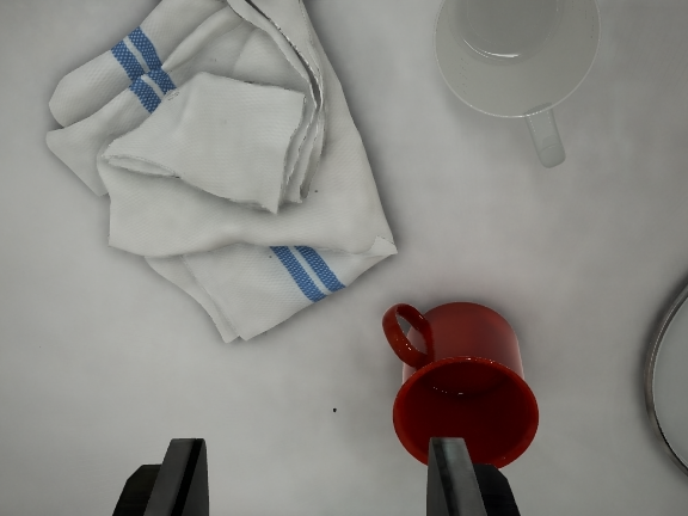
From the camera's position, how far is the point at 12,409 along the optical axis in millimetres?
658

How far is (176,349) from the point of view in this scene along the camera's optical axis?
24.27 inches

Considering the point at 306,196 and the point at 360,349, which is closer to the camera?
the point at 306,196

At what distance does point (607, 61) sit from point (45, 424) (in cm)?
49.5

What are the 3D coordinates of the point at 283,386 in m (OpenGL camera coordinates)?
(-0.045, -0.096, -0.621)

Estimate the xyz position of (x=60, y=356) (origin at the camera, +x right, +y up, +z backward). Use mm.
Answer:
(-215, -75, -630)

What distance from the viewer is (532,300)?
568mm

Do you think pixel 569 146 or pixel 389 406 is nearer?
pixel 569 146

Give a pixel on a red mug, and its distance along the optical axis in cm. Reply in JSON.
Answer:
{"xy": [492, 391], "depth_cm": 59.6}

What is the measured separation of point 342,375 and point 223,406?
0.097 metres

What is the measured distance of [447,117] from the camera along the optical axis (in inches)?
20.39

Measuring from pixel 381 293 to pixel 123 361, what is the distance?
0.205 meters

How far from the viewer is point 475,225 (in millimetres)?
548

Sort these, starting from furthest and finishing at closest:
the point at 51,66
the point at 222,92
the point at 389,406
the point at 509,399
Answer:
the point at 389,406 → the point at 509,399 → the point at 51,66 → the point at 222,92

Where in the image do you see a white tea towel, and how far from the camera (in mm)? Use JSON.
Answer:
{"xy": [226, 171], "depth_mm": 514}

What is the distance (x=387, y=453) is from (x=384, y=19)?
0.325 metres

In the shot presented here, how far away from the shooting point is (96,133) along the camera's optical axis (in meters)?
0.531

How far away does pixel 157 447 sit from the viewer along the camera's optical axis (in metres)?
0.660

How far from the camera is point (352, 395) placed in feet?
2.029
